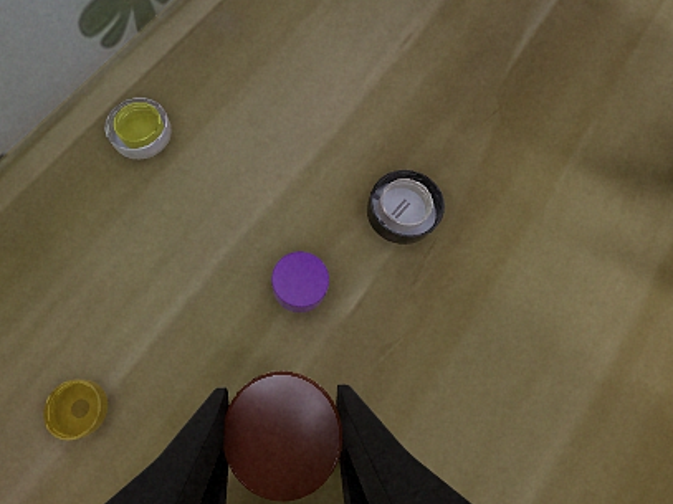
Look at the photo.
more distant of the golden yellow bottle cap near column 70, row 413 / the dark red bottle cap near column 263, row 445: the golden yellow bottle cap
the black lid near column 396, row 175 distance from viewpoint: 25.8 cm
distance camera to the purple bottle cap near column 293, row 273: 22.2 cm
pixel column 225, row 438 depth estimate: 9.4 cm
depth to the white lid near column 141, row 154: 24.7 cm
